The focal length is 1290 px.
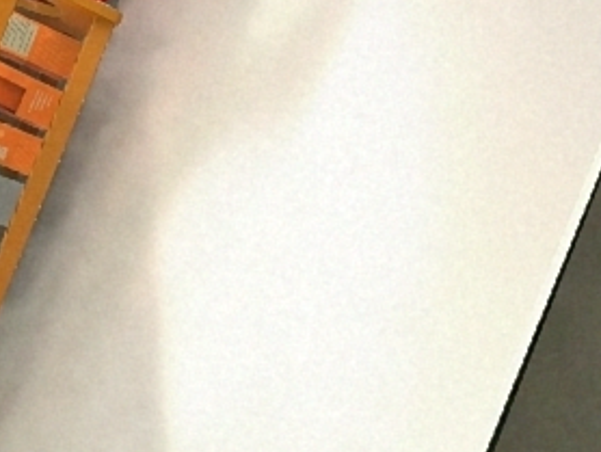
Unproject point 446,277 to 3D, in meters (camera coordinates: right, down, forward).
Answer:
(0.070, 0.025, 0.630)

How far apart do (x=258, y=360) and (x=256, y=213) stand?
128 millimetres

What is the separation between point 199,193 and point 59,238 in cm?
32.6

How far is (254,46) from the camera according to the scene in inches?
39.15

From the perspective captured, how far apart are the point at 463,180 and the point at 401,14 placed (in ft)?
0.583

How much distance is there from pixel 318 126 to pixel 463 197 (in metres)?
0.202

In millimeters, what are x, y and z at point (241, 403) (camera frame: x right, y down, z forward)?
(-35, 105, 762)

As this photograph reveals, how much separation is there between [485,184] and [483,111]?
1.92 inches

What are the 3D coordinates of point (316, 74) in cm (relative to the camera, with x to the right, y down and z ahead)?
(1.0, -10.1, 86.8)

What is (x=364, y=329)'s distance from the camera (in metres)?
0.676

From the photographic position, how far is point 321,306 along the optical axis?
72.7cm

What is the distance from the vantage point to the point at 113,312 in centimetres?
102.3

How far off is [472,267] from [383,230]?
96 millimetres

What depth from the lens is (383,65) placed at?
30.92 inches

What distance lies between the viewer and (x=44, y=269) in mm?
1250

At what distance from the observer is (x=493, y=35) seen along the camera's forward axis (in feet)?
2.256

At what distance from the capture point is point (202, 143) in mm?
1005

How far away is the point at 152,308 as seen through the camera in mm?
952
